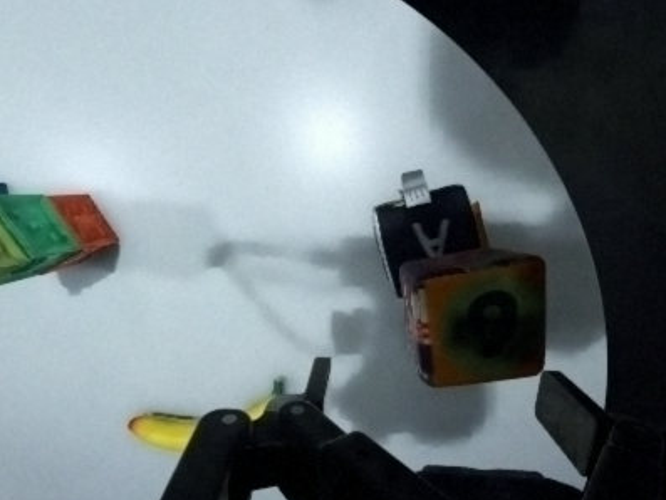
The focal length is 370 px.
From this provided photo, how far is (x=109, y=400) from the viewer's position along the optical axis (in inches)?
16.74

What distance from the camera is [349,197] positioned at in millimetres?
377

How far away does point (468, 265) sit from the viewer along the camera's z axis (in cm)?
22.8

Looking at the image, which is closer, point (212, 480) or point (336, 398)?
point (212, 480)

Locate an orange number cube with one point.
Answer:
(497,333)

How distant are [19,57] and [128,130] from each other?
0.109 meters

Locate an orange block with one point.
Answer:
[94,242]

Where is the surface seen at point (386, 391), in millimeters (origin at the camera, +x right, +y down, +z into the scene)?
(64, 168, 403)

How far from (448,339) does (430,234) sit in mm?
98

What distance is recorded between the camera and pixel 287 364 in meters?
0.406

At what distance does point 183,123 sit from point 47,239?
154mm

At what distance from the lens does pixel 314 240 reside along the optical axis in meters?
0.385

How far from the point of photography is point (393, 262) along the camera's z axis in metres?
0.303

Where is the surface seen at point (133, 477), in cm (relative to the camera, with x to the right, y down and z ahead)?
(-24.1, 28.7, 43.8)

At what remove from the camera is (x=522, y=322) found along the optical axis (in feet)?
0.725

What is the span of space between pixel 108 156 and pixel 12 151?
92mm

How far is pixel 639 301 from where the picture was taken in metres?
1.088
